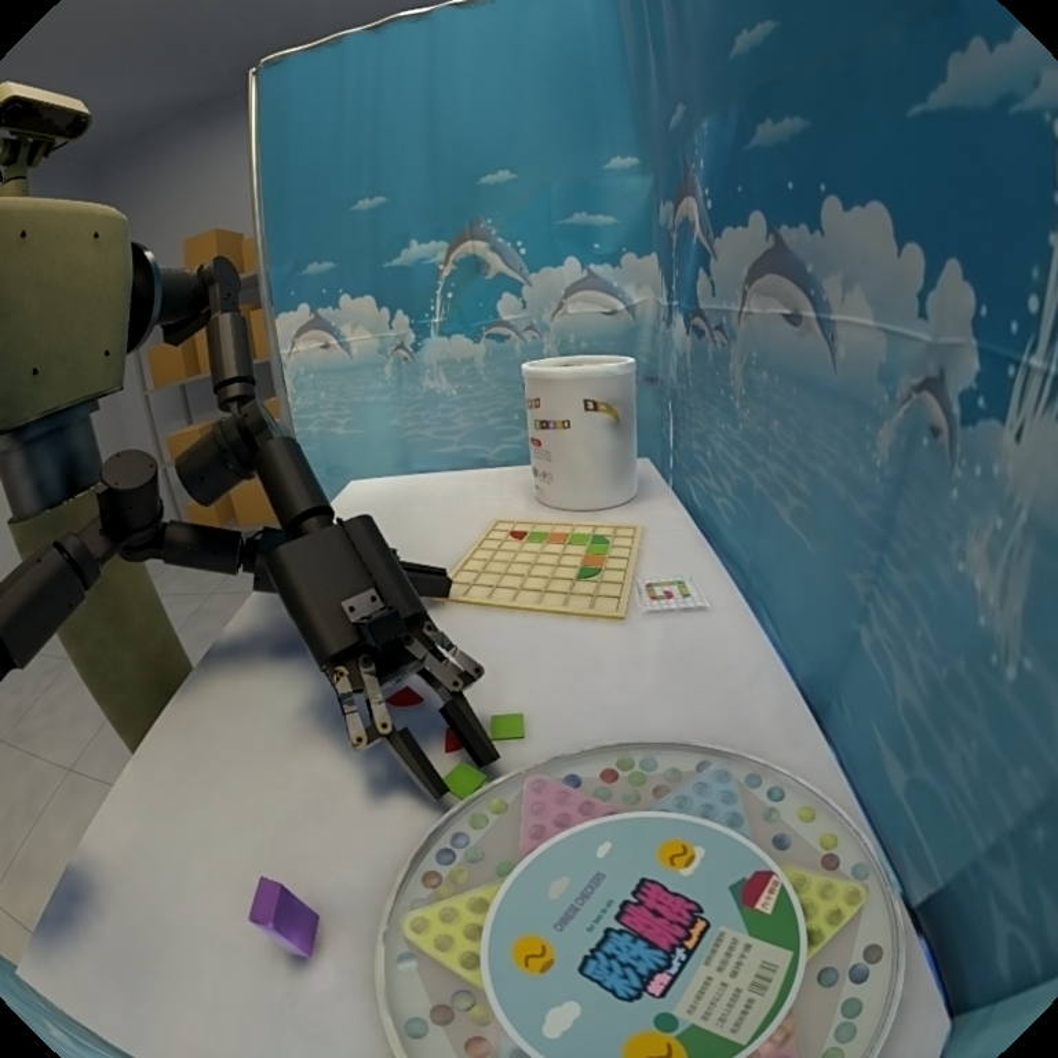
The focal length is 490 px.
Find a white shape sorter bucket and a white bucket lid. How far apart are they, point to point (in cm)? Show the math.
White shape sorter bucket: pixel (573, 440), depth ≈ 69.5 cm
White bucket lid: pixel (548, 371), depth ≈ 66.4 cm
Offset in the image plane ≈ 10.1 cm
Depth offset = 69.5 - 66.4 = 3.1 cm
Distance = sqrt(offset in the image plane^2 + depth offset^2) = sqrt(10.1^2 + 3.1^2) = 10.6 cm
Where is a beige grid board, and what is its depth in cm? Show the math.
Location: (511, 575)
Opposite edges: (461, 556), (633, 572)
Apparent span = sqrt((633 - 461)^2 + (572 - 556)^2) = 173 px
Physical span ≈ 22.2 cm
Depth = focal length * physical span / apparent span = 490 * 22.2 / 173 = 62.9 cm
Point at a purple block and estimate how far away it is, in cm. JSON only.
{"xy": [298, 934], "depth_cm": 18.4}
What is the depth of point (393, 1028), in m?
0.137
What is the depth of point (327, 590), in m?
0.327
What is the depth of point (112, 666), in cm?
40.5
